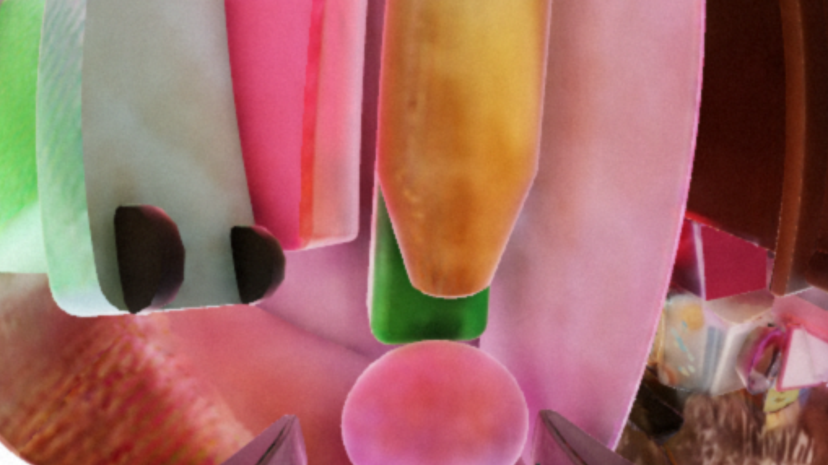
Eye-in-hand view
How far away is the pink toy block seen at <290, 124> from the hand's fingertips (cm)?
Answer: About 7.2 centimeters
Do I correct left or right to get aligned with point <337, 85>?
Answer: Left
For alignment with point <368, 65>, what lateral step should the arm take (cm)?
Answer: 1.3 centimeters to the left
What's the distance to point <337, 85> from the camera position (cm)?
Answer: About 10.1 centimeters
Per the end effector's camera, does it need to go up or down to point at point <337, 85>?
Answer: Up
